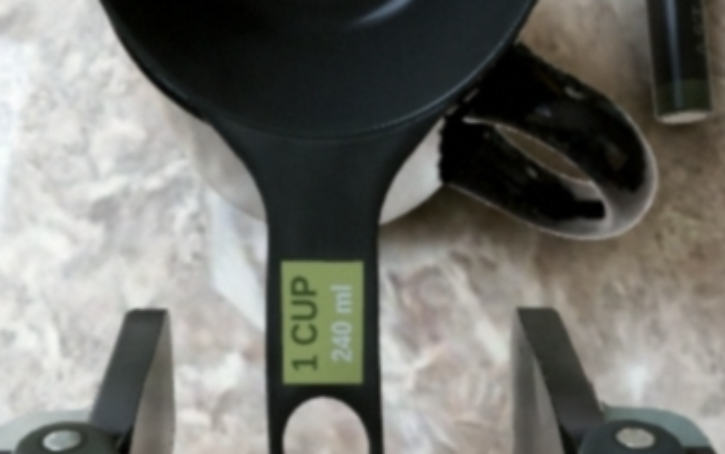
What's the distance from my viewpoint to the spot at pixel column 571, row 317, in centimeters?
Maybe 31.1 centimeters.
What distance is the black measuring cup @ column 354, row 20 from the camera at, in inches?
Somewhere near 9.4 inches.
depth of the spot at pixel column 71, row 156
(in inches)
It's about 12.4 inches away.
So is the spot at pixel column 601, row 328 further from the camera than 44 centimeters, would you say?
No.
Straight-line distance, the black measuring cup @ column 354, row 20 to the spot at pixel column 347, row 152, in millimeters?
Close to 37 millimeters.
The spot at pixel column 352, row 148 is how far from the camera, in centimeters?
21.4 centimeters from the camera.
